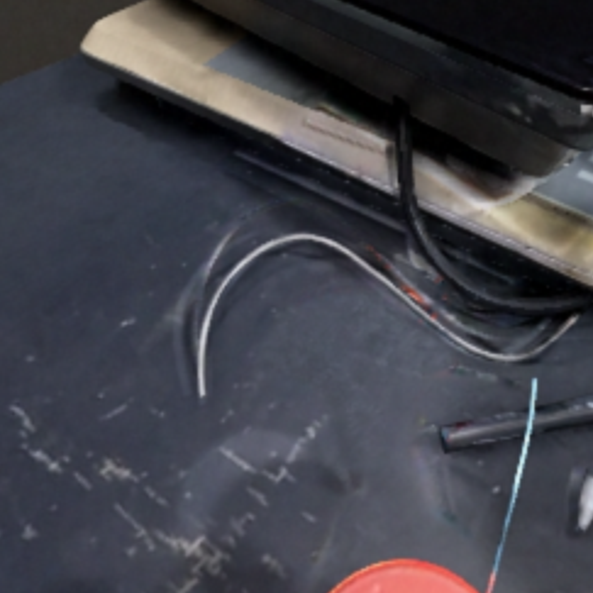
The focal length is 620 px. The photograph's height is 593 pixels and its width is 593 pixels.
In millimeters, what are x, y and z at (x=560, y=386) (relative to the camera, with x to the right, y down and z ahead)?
(103, 35, 235)

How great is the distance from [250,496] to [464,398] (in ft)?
0.276

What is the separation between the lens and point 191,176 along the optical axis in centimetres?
35.0

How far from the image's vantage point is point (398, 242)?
11.66 inches

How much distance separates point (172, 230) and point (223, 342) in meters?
0.078

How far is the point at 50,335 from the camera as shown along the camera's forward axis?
29.0cm

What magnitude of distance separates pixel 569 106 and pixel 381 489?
0.142 meters

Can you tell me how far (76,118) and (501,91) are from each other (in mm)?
307

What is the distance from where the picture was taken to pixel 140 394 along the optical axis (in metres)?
0.264

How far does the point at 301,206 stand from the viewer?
12.70 inches

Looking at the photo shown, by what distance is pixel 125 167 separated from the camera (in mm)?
363

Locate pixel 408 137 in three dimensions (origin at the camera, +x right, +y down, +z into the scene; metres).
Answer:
(0.045, -0.064, 0.239)

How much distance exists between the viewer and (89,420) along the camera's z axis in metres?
0.260

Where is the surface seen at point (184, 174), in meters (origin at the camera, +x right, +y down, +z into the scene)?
(-0.060, -0.069, 0.352)

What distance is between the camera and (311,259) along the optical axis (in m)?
0.297

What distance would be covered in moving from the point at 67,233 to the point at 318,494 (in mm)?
189

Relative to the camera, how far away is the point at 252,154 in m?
0.356
